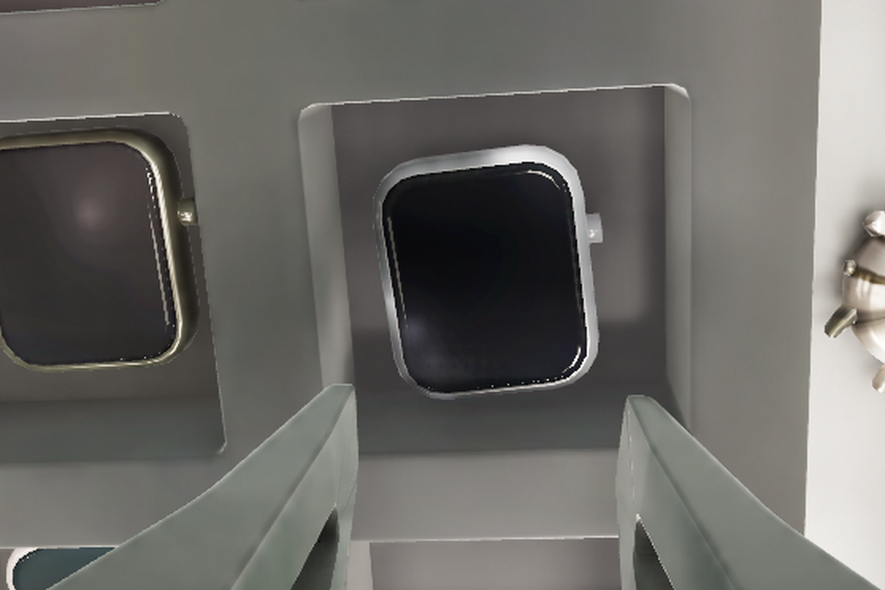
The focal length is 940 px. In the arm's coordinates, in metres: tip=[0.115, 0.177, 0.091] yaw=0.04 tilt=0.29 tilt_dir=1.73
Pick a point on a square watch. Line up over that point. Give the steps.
Square watch: at (105, 275)
Spot straight below the gripper: (500, 308)
Error right in the image ≈ -0.070 m
Error up in the image ≈ 0.003 m
Image right, in the arm's axes = (cos(yaw), sin(yaw)) = (cos(0.04), sin(0.04)) = (0.999, 0.040)
Image up, in the arm's axes = (-sin(yaw), cos(yaw)) = (-0.040, 0.999)
Move = error right · image right + error up · image up = -0.070 · (0.999, 0.040) + 0.003 · (-0.040, 0.999) = (-0.070, 0.000) m
New position = tip + move = (0.115, 0.177) + (-0.070, 0.000) = (0.045, 0.177) m
Length of the move = √((-0.070)² + 0.000²) = 0.070 m
Already lined up (within 0.02 m)? 0.070 ≥ 0.02, so no
